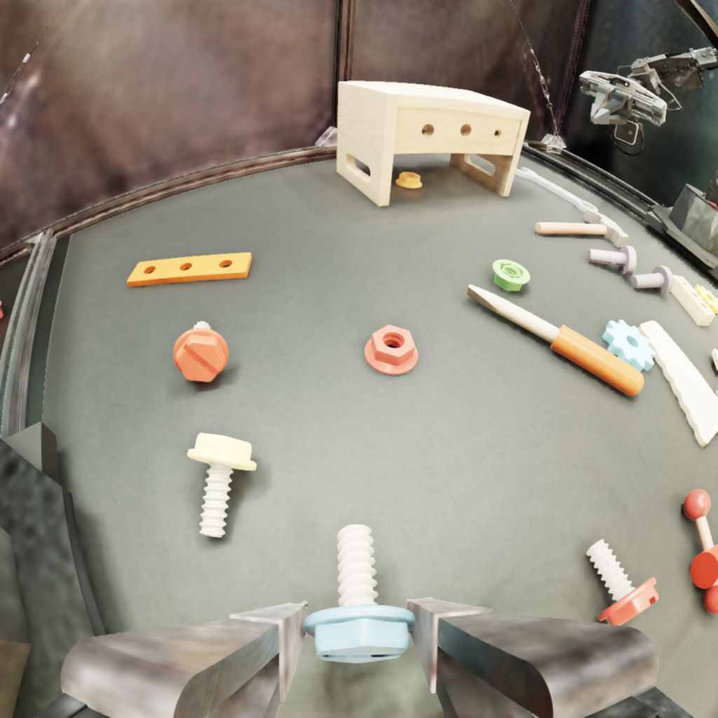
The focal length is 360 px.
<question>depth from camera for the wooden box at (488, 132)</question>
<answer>34.2 cm</answer>
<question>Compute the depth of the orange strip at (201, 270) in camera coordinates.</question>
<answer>26.7 cm</answer>
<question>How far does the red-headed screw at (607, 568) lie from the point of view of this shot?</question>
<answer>12.4 cm</answer>
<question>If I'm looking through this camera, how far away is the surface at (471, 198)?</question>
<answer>40.7 cm</answer>
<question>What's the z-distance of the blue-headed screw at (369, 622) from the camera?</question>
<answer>7.6 cm</answer>
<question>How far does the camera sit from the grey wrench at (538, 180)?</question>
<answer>49.0 cm</answer>
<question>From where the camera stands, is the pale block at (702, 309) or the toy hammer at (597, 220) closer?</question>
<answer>The pale block</answer>
